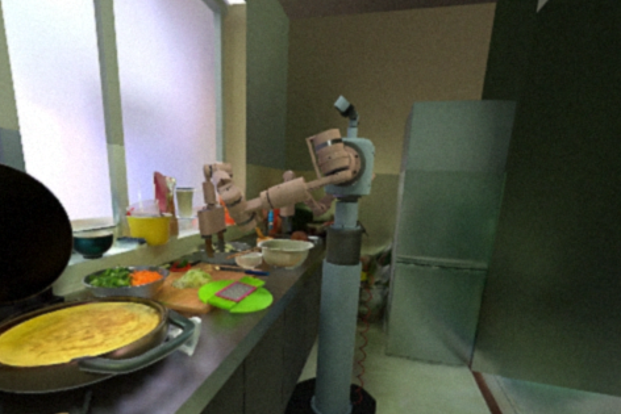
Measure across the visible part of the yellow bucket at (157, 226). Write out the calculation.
True size ≈ 21.1 cm
Opposite edges: (131, 204), (166, 242)
Apparent size = sqrt((166 - 131)^2 + (242 - 204)^2) = 52 px
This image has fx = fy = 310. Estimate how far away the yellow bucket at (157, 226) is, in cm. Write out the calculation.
Distance from the camera = focal length * true size / apparent size = 310 * 21.1 / 52 = 125.8 cm
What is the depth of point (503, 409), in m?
1.65
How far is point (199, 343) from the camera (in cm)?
77.1
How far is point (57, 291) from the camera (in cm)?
90.4
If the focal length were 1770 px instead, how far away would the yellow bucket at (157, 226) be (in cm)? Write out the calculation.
Distance from the camera = focal length * true size / apparent size = 1770 * 21.1 / 52 = 718.2 cm
